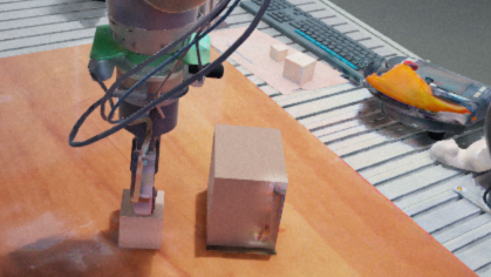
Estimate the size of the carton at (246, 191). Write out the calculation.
Real size ≈ 18.6 cm
Edges: (242, 253), (252, 127)
Size in pixels = sqrt((252 - 242)^2 + (253 - 127)^2) = 126 px
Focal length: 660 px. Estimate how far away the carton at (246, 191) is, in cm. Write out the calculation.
Depth = focal length * real size / size in pixels = 660 * 18.6 / 126 = 97.4 cm
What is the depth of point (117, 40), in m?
0.751
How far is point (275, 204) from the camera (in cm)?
91.7
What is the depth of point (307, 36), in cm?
155.1
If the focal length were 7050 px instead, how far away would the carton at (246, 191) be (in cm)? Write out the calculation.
Depth = focal length * real size / size in pixels = 7050 * 18.6 / 126 = 1040.7 cm
